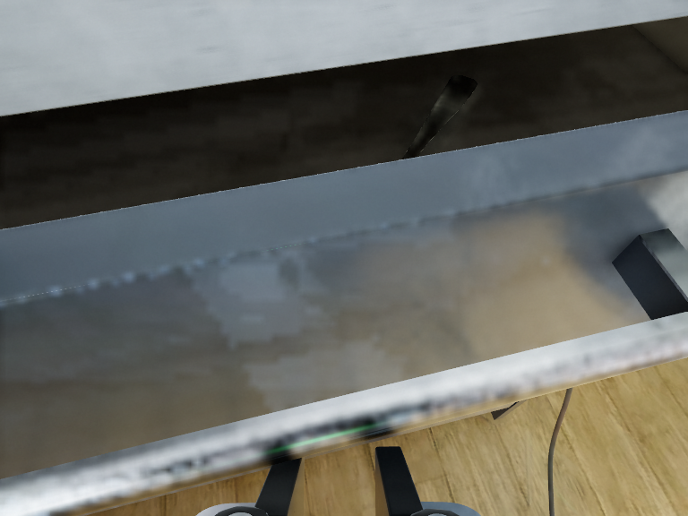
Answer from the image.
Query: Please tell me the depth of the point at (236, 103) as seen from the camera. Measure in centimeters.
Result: 29.0 centimeters.
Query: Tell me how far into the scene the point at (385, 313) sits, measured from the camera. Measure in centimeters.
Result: 12.8 centimeters.
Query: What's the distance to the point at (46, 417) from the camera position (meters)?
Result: 0.133 meters.
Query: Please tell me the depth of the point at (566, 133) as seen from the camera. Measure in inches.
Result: 4.1 inches.
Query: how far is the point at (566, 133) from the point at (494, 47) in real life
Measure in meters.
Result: 0.264 meters.
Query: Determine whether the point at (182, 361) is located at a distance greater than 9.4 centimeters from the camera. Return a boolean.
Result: True
